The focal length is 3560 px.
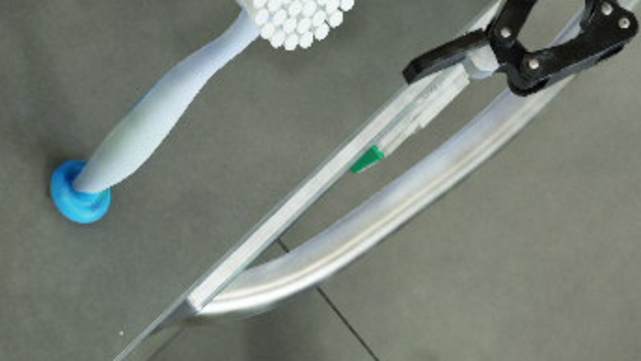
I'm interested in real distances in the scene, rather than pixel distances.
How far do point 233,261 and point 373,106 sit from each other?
0.106 m

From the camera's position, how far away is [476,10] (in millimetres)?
1836

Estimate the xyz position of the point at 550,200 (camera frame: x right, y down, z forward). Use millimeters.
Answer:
(189, 16, 2920)

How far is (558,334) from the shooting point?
2883mm

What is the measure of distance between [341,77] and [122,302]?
0.183 meters

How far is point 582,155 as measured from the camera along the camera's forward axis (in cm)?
295.1

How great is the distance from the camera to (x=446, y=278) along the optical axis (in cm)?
284.3

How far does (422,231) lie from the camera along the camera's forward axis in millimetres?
2844

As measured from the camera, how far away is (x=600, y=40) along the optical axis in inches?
62.97

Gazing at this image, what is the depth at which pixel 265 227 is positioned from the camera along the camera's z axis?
177.9 cm

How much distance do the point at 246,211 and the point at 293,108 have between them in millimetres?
64

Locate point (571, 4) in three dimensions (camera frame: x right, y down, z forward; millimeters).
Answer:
(211, -148, 2993)

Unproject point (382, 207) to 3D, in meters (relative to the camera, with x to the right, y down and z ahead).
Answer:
(0.033, 0.014, 1.869)

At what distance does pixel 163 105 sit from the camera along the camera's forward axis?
1602 millimetres

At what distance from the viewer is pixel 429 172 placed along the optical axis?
1.893 m
